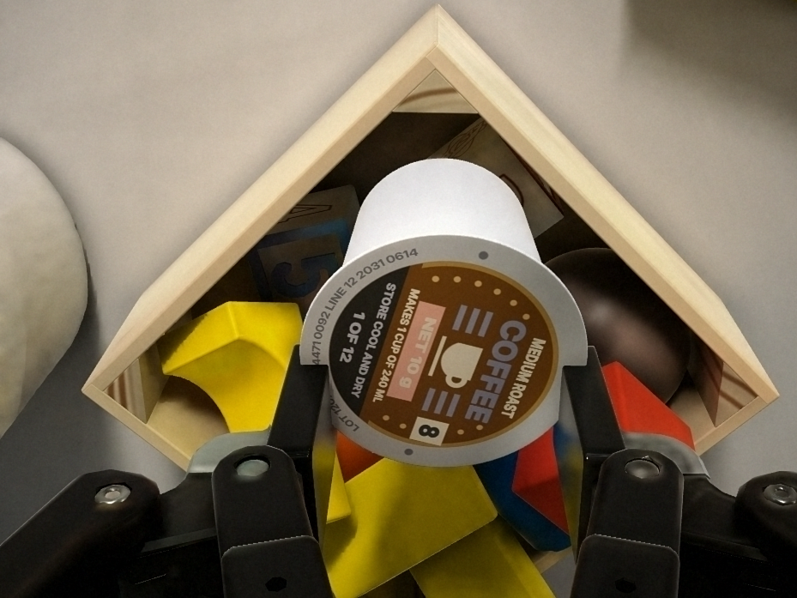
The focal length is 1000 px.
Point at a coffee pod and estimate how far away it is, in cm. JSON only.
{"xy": [438, 267], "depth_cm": 16.4}
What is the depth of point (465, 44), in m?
0.267
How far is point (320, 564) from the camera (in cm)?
11.7
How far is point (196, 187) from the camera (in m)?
0.307
